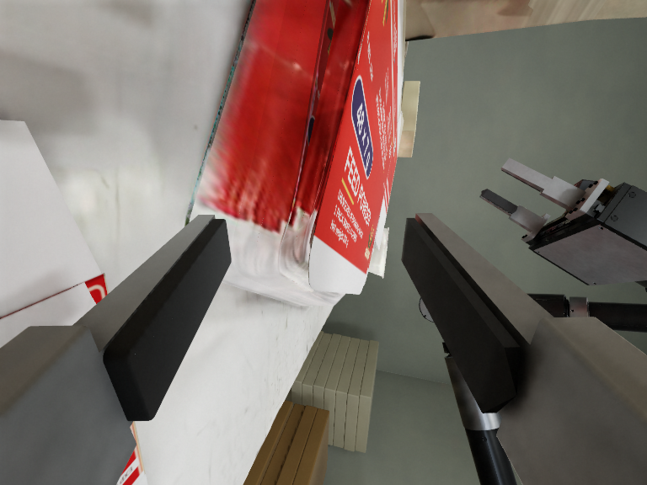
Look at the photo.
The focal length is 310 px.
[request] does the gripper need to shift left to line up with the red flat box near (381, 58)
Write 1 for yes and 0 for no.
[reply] 0
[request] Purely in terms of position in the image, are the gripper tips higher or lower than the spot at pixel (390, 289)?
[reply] higher
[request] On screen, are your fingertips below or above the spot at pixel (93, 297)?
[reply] above
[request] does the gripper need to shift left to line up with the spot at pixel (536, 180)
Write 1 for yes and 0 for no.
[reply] 0
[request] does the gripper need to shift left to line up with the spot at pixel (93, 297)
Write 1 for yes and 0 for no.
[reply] 1
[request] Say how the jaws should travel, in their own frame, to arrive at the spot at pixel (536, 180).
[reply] right by 22.9 cm, down by 4.6 cm, forward by 23.9 cm
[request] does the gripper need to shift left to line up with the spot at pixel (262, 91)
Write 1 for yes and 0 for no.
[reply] 1
